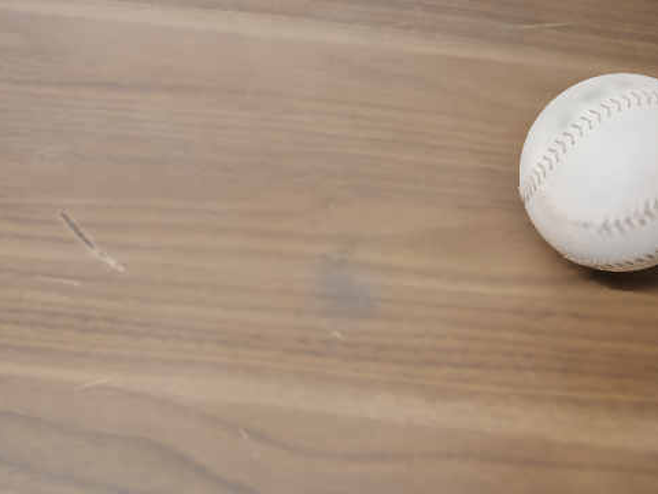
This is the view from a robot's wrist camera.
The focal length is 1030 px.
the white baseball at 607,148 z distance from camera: 35.3 centimeters
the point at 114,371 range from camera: 38.9 centimeters
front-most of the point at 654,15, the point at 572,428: the point at 572,428
